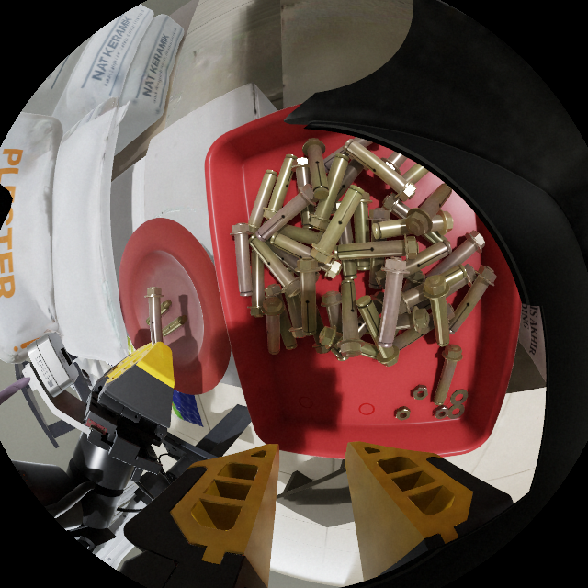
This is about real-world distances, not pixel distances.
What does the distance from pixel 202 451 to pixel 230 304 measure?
0.359 metres

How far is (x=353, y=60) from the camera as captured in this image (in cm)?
13.3

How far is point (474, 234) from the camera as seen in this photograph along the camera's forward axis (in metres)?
0.124

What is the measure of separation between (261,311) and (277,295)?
20 millimetres

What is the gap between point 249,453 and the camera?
6.7 cm

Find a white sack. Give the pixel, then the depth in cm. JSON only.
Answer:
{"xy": [86, 290], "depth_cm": 21.7}

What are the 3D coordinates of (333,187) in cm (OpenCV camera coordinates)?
(2.8, -7.5, 14.7)

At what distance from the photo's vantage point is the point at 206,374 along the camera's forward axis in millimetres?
228

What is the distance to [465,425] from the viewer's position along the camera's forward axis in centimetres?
15.1

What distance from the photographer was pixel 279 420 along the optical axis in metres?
0.225

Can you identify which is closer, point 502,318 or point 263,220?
point 502,318

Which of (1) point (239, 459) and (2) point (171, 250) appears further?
(2) point (171, 250)

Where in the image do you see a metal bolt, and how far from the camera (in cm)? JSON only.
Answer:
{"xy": [455, 350], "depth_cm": 14.3}

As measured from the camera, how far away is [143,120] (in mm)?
312

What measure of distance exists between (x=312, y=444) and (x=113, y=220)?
1.632 feet

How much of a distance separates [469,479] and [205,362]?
24.1cm

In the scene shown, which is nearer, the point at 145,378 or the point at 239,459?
the point at 239,459

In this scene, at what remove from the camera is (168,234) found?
0.209 metres

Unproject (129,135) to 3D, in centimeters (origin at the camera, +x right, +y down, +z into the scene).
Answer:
(-38.9, -37.4, 33.8)
